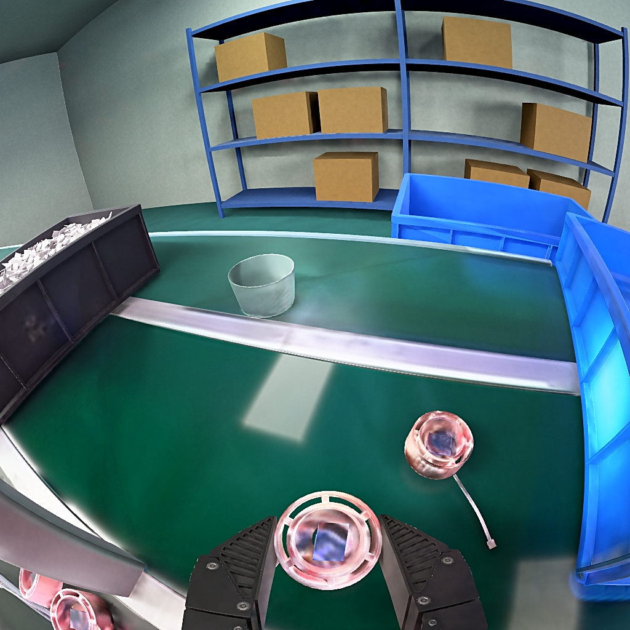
Q: Distance of point (45, 313) from the lens?
A: 35.5 centimetres.
Q: how far away is the round tub @ (263, 274) from the camera in this shot
A: 47.5 centimetres.
Q: How far is the pink housing @ (349, 536) from where the picture was taken?
A: 14.1 centimetres.
Q: how far away is point (432, 227) from the camera in this shot
A: 57.3 centimetres.
Q: distance from camera to point (427, 464)?
A: 21.2 centimetres.
Q: Verify: point (211, 563) has smaller depth from the camera than point (226, 603).
A: Nope.
